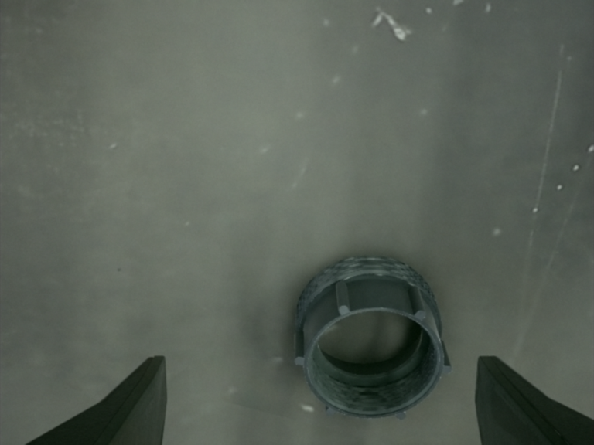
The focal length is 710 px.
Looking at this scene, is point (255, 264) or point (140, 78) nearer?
point (140, 78)

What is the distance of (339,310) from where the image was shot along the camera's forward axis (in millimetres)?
245

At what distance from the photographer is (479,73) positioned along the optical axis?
0.784 ft

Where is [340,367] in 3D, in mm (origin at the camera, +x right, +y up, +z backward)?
(18, -60, -290)

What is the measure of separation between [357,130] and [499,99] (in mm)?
50

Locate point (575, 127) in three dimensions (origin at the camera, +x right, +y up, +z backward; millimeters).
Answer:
(98, 33, -248)

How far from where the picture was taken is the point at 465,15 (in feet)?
0.755

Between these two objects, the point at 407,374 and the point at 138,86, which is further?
the point at 407,374

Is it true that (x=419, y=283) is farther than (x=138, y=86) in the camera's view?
Yes

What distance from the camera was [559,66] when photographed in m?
0.238

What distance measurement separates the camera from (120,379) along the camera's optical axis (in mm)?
300

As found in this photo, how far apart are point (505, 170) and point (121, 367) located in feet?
0.572

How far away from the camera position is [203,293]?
280mm

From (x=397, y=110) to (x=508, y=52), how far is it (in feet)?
0.134

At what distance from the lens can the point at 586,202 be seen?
0.262m

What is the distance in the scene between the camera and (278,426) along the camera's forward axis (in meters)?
0.313

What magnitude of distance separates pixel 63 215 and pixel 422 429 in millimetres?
179

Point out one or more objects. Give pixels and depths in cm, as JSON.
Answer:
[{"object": "dark grey pipe ring", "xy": [358, 275], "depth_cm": 26.1}]
